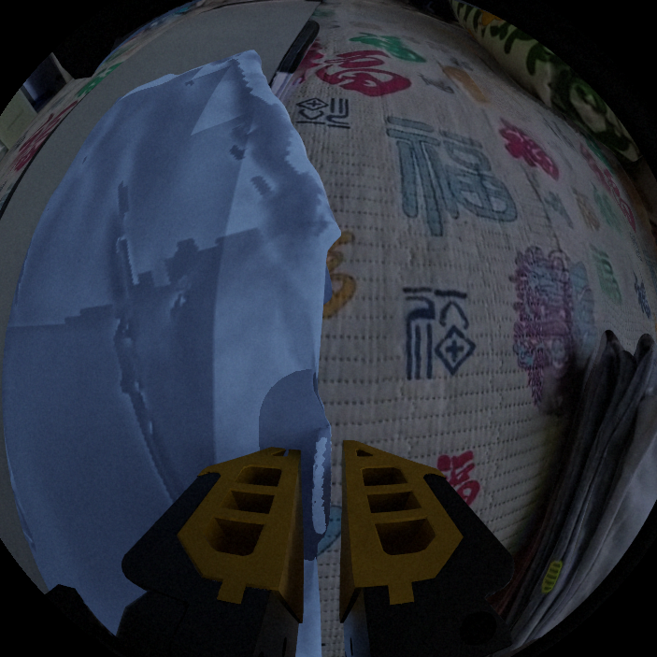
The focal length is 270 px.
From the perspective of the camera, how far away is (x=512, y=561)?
0.96 inches

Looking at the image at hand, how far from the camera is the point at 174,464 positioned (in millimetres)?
83

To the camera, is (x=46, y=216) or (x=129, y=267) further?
(x=46, y=216)

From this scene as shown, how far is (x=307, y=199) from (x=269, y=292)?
4.1 cm

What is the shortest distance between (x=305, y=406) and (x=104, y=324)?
11.2 centimetres

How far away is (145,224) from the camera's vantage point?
0.113 metres

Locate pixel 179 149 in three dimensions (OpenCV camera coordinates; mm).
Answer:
(-95, -114, 126)

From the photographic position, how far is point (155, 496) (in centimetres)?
8.3

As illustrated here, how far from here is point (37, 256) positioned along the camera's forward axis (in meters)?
0.122

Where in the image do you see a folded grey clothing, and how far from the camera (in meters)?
(592, 409), 0.130 meters

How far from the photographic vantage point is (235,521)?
0.135 ft

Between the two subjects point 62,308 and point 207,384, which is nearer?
point 207,384

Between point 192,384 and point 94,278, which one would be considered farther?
point 94,278

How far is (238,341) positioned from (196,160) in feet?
0.373

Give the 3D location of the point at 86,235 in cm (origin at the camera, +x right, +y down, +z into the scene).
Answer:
(-16.2, -6.2, 12.0)

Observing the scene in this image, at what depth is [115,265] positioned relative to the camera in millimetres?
110

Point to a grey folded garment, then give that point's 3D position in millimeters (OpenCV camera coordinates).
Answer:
(623, 395), at (221, 51, 108)

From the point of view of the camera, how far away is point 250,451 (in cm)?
7.8

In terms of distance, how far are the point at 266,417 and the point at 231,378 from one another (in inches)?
0.68
